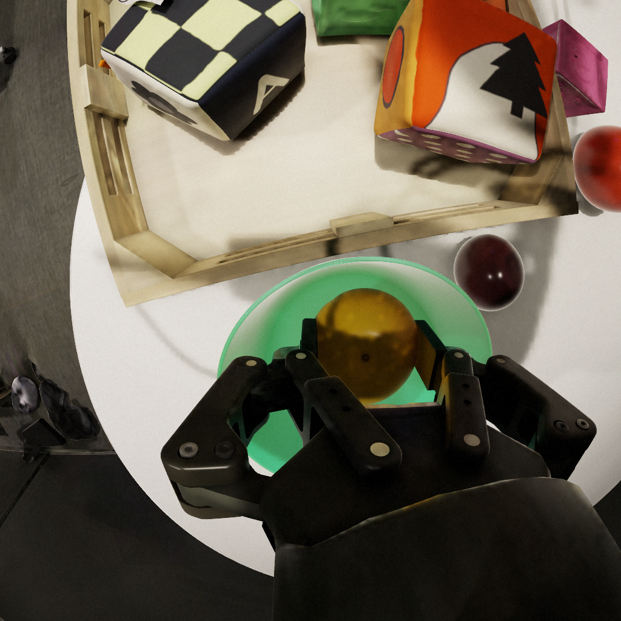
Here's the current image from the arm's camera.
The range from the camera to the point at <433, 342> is fourteen centimetres.
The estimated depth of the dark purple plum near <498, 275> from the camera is eighteen centimetres.
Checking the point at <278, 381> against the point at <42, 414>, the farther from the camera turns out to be the point at <42, 414>.
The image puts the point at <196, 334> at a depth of twenty-four centimetres.
